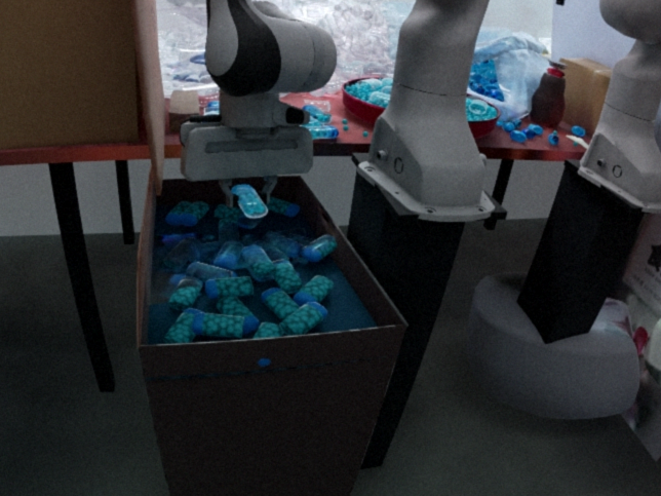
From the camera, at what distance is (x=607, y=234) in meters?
0.850

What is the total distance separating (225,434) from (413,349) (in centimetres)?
37.6

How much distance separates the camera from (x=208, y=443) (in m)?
0.672

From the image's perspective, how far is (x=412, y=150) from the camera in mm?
621

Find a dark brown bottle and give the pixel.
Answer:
(552, 113)

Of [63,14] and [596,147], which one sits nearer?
[63,14]

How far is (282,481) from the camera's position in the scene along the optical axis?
0.788m

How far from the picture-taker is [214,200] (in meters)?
0.962

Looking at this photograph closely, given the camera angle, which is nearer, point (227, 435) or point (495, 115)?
point (227, 435)

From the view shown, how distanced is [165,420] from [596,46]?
1.344 meters

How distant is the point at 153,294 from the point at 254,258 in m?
0.168

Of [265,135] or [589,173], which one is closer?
[265,135]

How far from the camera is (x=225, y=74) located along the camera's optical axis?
0.498 meters

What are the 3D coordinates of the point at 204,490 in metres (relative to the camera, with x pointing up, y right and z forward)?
(-0.428, -0.212, 0.751)

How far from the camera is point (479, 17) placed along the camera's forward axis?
592 mm

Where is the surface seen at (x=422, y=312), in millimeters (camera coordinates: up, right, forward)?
(-112, 159, 818)

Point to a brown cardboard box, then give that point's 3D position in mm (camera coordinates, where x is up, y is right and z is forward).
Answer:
(157, 163), at (107, -221, 581)

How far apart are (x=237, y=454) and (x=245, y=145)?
47.8 cm

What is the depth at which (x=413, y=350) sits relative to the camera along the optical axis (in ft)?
2.853
